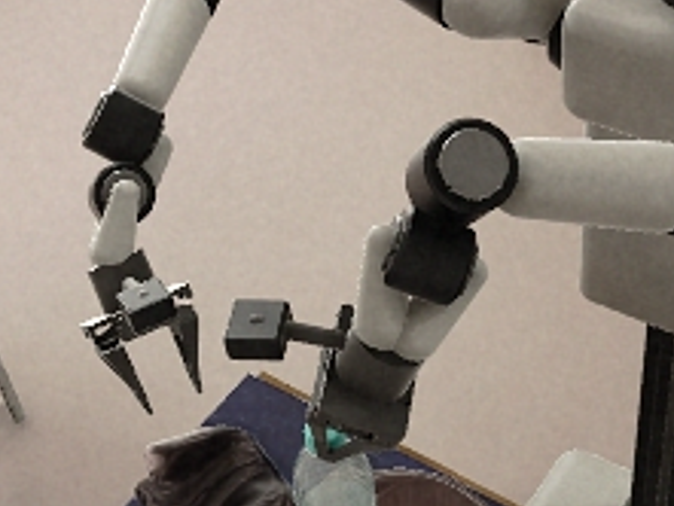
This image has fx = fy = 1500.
If you measured from the camera, would point (587, 239) or point (580, 10) be closer?
point (580, 10)
What distance is point (123, 489) from the camera at, in cm?
266 cm
Looking at this photo, is point (297, 440) or point (556, 227) farther from where the picture was taken?
point (556, 227)
is point (620, 406) closer than 200 cm to the camera
Answer yes or no.
no
Depth of point (568, 489) from the viewer, in cm?
234 cm
Give an estimate of the distance between point (580, 10) and point (556, 227). I need it in cm.
166 cm
